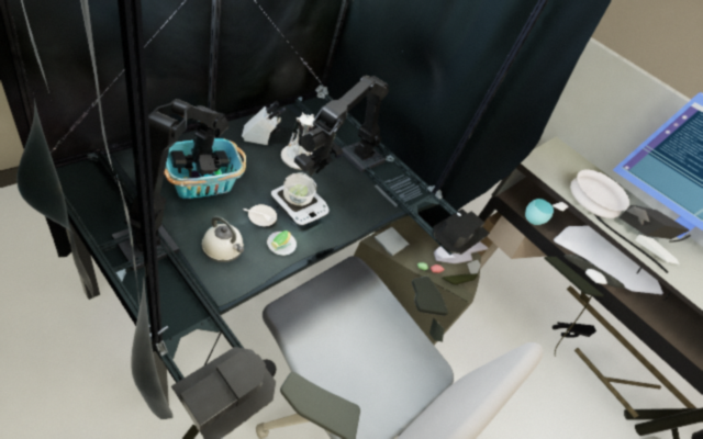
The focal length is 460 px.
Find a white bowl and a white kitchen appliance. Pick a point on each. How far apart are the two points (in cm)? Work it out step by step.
White bowl: at (593, 186), depth ≈ 188.3 cm
White kitchen appliance: at (317, 211), depth ≈ 163.9 cm
Difference in the image plane ≈ 112.8 cm
Depth difference = 188.3 - 163.9 = 24.4 cm
Total distance = sqrt(difference in the image plane^2 + depth difference^2) = sqrt(112.8^2 + 24.4^2) = 115.4 cm
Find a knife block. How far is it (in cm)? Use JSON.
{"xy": [255, 126], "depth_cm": 176.2}
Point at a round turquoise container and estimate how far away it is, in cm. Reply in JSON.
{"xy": [544, 211], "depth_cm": 199.3}
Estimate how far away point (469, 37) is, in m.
1.551
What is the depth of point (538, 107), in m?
1.517
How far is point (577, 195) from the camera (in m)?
1.767
